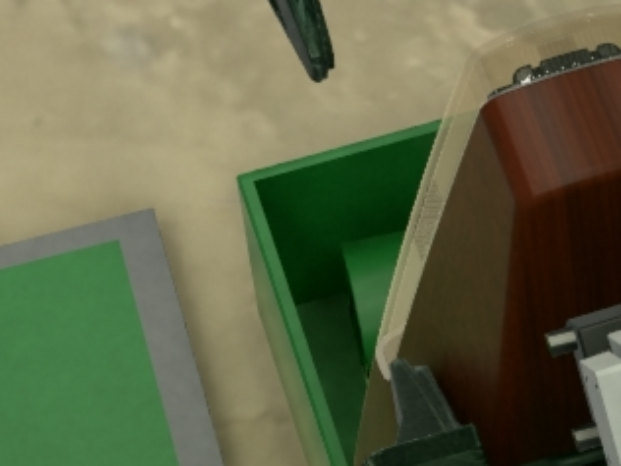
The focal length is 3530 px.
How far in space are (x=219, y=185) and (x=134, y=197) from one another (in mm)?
25

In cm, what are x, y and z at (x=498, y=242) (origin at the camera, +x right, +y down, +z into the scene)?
(3.6, 0.2, 68.3)

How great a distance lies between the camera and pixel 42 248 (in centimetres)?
100.9

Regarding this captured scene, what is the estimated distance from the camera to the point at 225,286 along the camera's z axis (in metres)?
1.011

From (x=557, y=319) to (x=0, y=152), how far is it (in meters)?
0.381

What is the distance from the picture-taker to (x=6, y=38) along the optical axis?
106.4 cm

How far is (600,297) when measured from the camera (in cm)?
68.8

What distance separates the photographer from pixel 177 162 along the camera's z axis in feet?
3.396

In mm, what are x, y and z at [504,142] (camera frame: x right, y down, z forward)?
(37, -17, 672)

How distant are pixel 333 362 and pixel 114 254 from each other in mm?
71

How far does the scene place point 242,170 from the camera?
1.032 m

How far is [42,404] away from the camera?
38.64 inches

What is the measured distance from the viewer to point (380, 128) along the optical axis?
3.400ft

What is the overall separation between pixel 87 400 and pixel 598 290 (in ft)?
1.048

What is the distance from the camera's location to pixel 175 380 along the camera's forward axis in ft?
3.223

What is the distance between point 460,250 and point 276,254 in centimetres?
22.5

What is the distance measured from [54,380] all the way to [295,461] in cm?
7.1

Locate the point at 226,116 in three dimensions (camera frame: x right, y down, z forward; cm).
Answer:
(-2.5, -3.4, 104.3)
